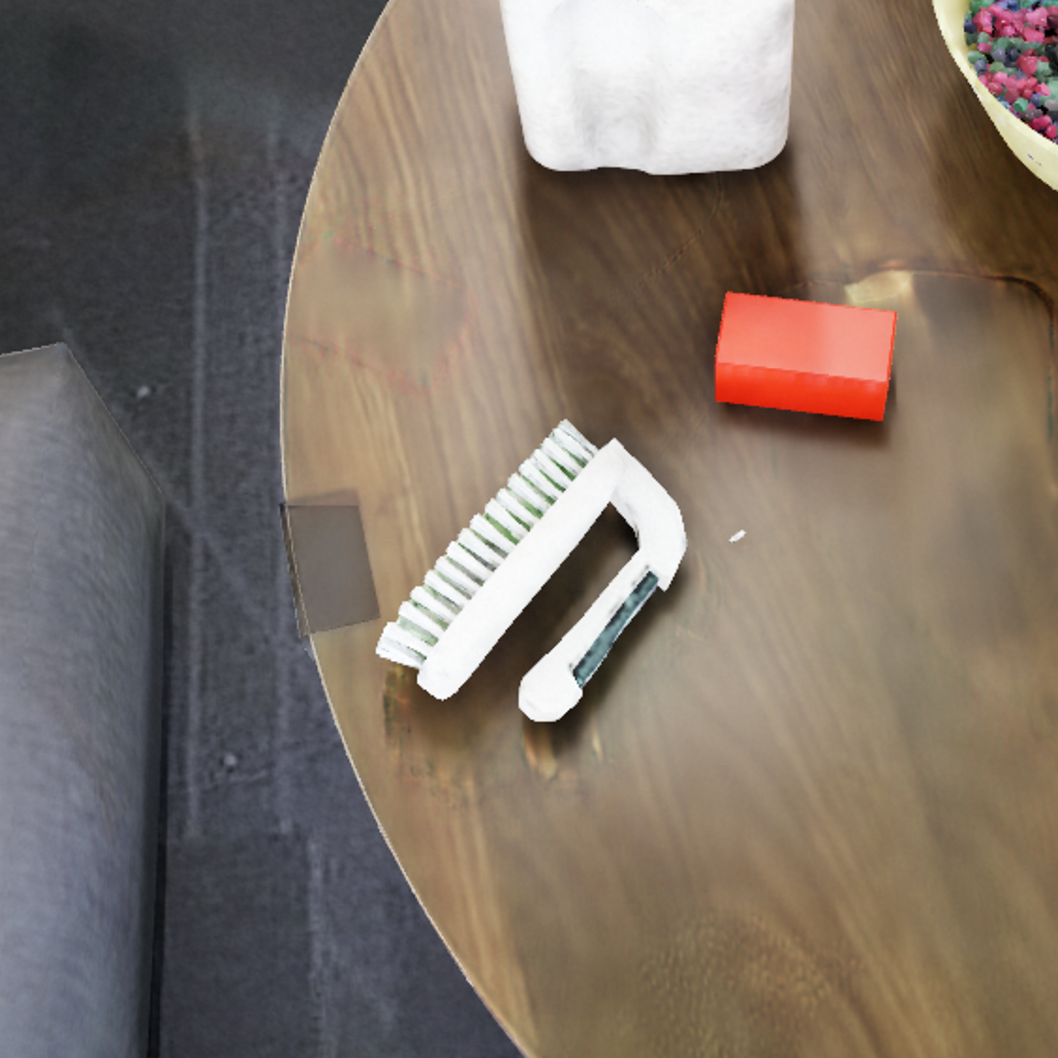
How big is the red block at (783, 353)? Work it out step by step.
True size ≈ 5.9 cm
Endpoints: (718, 345), (890, 366)
Size in the image = √((890 - 718)² + (366 - 345)²) = 173 px
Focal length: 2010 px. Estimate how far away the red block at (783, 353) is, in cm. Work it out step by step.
Distance from the camera = focal length · true size / size in the image = 2010 · 5.9 / 173 = 68.5 cm
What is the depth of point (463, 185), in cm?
75.2
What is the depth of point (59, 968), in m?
1.435
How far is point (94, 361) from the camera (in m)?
1.973
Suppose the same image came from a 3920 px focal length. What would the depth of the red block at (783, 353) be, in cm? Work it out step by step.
Distance from the camera = focal length · true size / size in the image = 3920 · 5.9 / 173 = 133.7 cm
